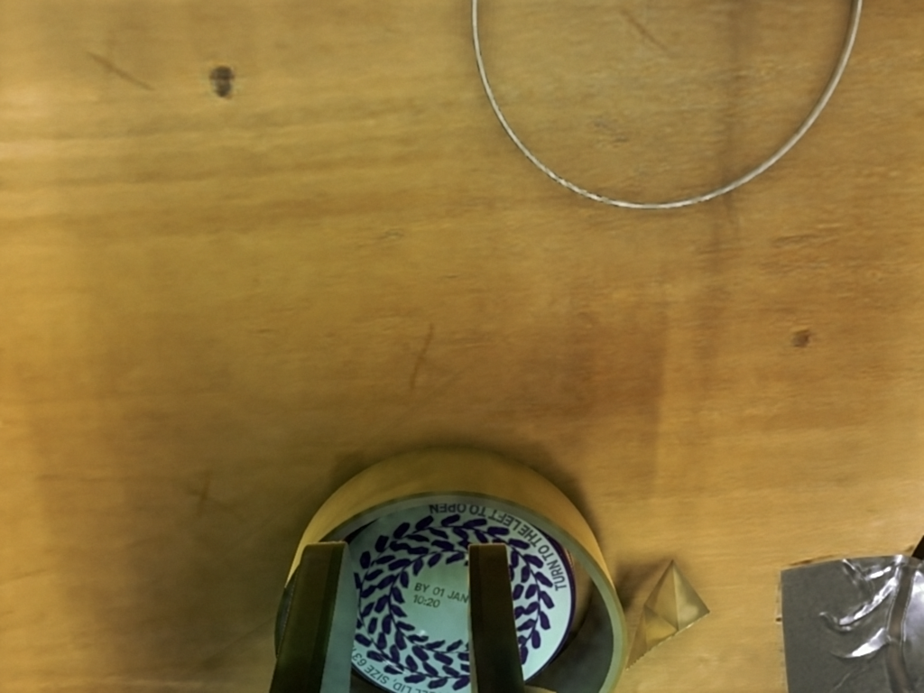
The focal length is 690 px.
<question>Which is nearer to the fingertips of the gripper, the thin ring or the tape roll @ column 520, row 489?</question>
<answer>the tape roll</answer>
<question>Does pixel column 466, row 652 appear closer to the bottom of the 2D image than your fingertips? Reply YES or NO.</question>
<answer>YES</answer>
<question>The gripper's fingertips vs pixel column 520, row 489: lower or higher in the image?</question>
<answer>lower</answer>
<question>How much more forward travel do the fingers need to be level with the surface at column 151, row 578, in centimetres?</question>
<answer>3.5 cm</answer>
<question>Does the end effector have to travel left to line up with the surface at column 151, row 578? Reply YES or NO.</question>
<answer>YES</answer>
